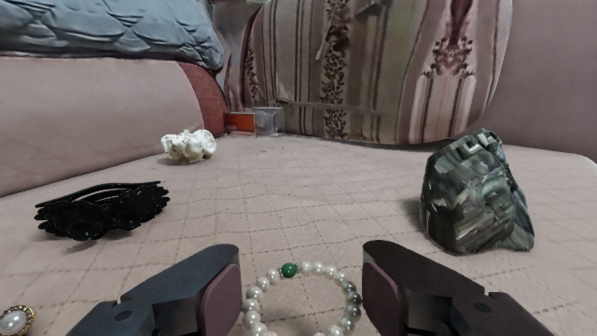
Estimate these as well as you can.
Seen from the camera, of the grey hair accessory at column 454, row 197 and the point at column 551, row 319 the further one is the grey hair accessory at column 454, row 197.
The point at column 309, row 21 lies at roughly 0.568 metres from the camera.
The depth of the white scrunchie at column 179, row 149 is 0.426 metres.
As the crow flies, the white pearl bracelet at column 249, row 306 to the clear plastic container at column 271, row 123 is 0.522 metres.
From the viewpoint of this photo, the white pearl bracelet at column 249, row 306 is 0.135 metres away.
